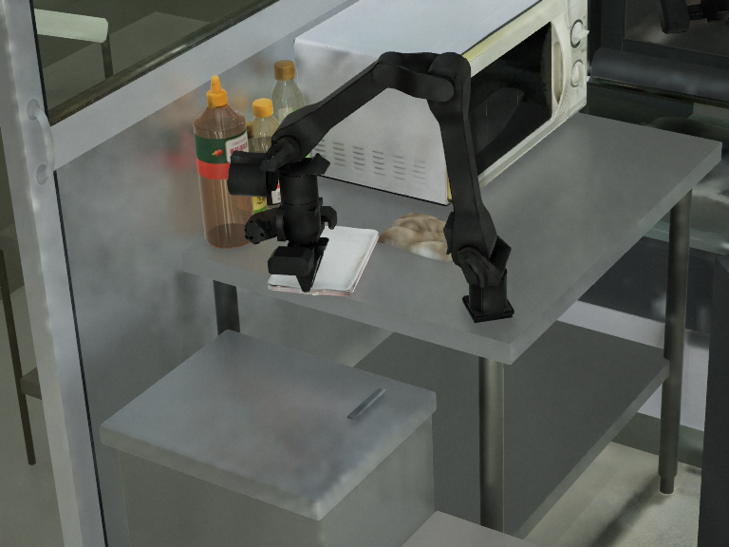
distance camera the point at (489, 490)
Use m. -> 2.78
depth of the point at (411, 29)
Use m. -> 2.99
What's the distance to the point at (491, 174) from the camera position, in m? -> 3.00
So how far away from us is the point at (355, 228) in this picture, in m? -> 2.89
